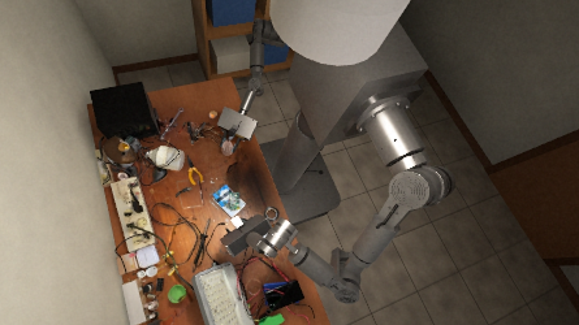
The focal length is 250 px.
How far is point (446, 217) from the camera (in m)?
2.070
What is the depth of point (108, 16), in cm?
167.6
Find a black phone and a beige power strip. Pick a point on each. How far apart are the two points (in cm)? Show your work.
Black phone: pixel (279, 294), depth ≈ 98.1 cm
Beige power strip: pixel (122, 186), depth ≈ 101.1 cm
Difference across the image ≈ 75.2 cm
Depth difference = 101.1 - 98.1 = 3.0 cm
Total distance = √(difference across the image² + depth difference²) = √(75.2² + 3.0²) = 75.3 cm
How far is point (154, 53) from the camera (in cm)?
204.6
